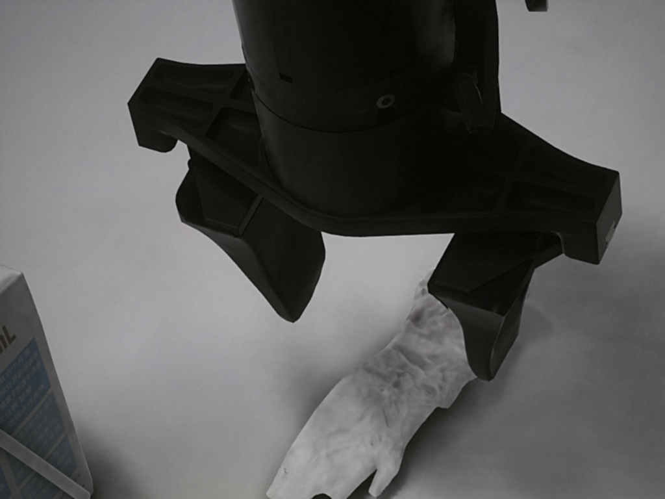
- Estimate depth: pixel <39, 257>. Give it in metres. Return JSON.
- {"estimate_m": 0.769}
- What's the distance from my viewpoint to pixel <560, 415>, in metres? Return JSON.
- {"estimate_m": 0.693}
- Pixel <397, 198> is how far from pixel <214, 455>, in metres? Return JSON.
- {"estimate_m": 0.159}
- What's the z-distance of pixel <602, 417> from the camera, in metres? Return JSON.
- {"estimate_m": 0.690}
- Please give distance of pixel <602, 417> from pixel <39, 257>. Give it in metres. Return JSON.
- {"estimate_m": 0.216}
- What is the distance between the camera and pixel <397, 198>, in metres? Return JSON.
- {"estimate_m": 0.573}
